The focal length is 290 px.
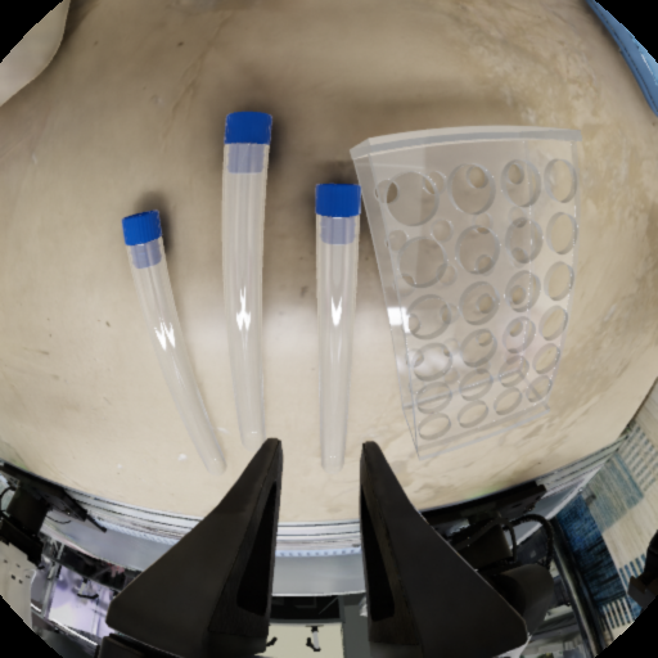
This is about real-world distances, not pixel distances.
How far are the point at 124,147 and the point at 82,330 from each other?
9.8 centimetres

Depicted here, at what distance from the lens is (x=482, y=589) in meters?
0.033

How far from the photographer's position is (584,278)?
0.121 meters

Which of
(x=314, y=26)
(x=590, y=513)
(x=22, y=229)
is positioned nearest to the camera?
(x=314, y=26)

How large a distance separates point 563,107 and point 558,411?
215 millimetres

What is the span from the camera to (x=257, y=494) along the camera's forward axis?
65 mm

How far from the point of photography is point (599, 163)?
87 millimetres

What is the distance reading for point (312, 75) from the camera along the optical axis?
0.246ft

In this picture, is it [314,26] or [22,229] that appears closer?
[314,26]

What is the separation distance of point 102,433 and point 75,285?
0.122 metres

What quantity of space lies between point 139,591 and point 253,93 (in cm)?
13.9

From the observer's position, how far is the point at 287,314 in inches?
4.83

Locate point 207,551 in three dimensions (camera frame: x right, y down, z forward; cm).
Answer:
(-2.4, 4.5, 4.3)

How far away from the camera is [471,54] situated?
6.8cm

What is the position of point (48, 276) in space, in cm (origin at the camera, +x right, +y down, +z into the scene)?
(-14.9, -2.8, 10.1)

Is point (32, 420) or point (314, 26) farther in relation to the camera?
point (32, 420)

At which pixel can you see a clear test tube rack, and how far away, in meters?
[445, 411], 0.112 meters

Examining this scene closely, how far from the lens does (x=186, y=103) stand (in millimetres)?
76
